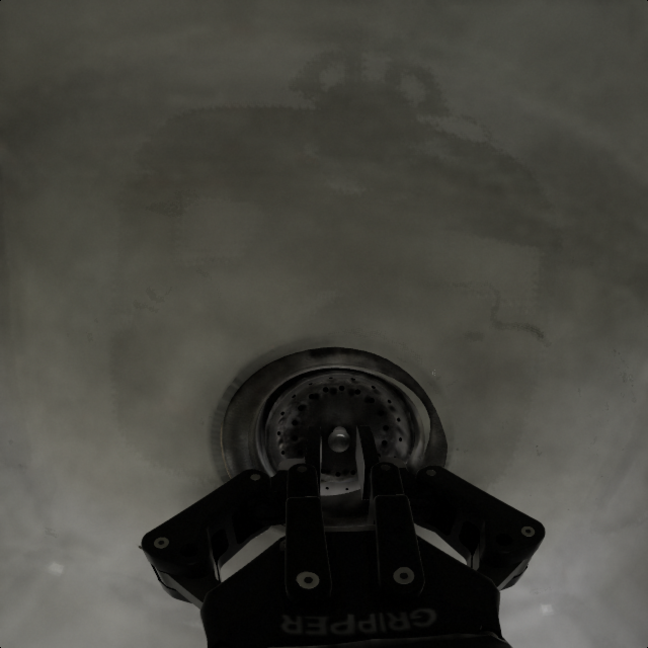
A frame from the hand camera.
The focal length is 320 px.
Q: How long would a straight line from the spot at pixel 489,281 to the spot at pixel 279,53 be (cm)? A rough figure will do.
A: Approximately 12 cm
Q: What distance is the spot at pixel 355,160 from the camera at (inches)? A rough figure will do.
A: Approximately 4 in
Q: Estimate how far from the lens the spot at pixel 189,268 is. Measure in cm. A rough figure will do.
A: Approximately 12 cm
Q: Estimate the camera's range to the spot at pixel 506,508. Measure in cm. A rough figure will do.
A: Approximately 8 cm
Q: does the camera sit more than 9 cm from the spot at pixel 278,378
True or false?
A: True
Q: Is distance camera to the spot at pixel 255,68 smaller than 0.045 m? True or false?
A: False
